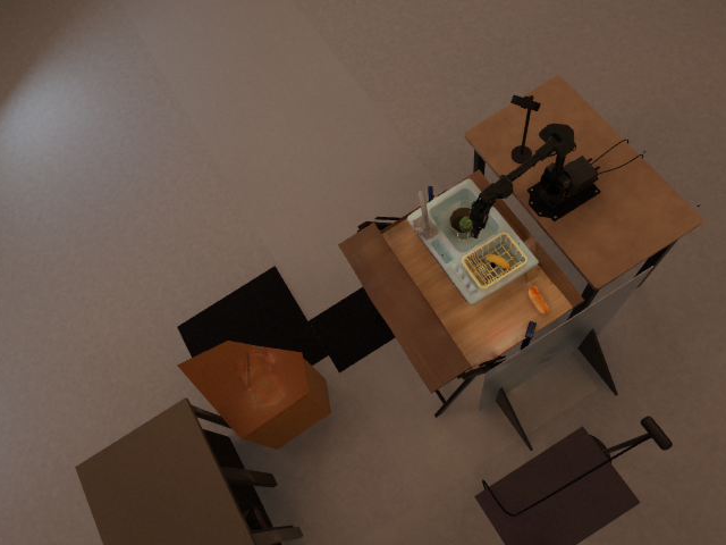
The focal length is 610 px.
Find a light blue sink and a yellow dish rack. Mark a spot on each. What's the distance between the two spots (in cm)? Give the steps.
Light blue sink: pixel (450, 251), depth ≈ 204.1 cm
Yellow dish rack: pixel (480, 281), depth ≈ 201.9 cm
Difference across the image ≈ 13.6 cm
Depth difference = 204.1 - 201.9 = 2.2 cm
Distance = √(difference across the image² + depth difference²) = √(13.6² + 2.2²) = 13.8 cm
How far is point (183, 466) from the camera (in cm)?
208.1
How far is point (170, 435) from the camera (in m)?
2.128
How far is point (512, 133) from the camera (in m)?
2.327
